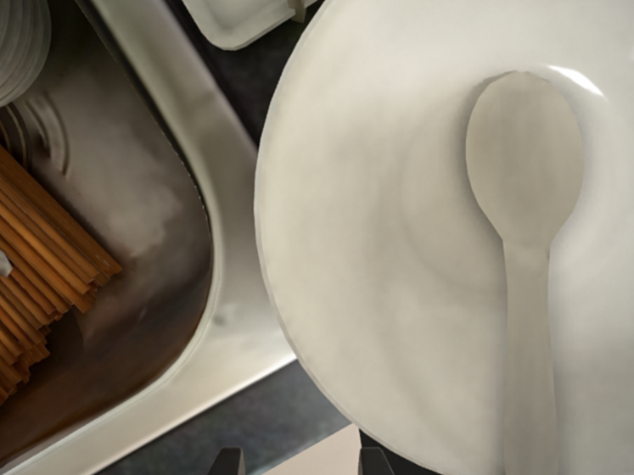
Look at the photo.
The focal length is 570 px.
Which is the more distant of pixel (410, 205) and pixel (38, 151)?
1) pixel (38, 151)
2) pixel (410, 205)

1)

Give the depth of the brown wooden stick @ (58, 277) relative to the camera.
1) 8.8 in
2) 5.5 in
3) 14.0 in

3)

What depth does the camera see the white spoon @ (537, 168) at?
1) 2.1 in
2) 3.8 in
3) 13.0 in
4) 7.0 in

4)

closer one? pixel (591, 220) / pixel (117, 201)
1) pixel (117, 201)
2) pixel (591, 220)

2)

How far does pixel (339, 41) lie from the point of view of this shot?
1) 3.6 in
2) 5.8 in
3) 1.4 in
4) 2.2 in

2)

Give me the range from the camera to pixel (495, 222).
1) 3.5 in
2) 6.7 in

2)

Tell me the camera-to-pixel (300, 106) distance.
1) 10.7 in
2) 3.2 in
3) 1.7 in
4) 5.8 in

4)

